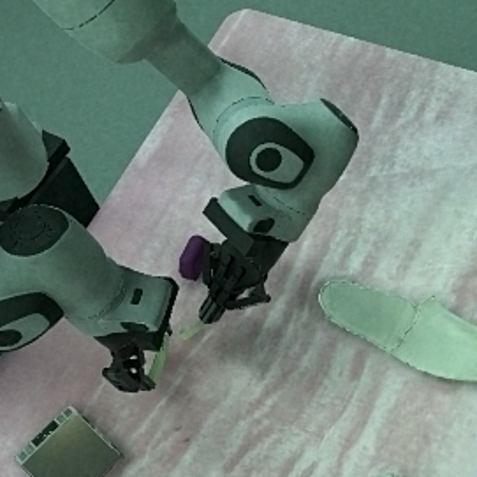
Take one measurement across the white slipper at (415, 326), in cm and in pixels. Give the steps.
Actual size ≈ 10.3 cm
Opposite edges: (399, 358), (433, 295)
Size in the image = sqrt((433 - 399)^2 + (358 - 295)^2) = 72 px
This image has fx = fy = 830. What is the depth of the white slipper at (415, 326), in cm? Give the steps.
Distance from the camera = focal length * actual size / size in the image = 830 * 10.3 / 72 = 118.7 cm
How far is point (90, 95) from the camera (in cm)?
241.7
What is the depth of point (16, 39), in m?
2.54
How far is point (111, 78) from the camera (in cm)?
244.5
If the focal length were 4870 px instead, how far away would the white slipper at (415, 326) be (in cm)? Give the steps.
Distance from the camera = focal length * actual size / size in the image = 4870 * 10.3 / 72 = 696.7 cm
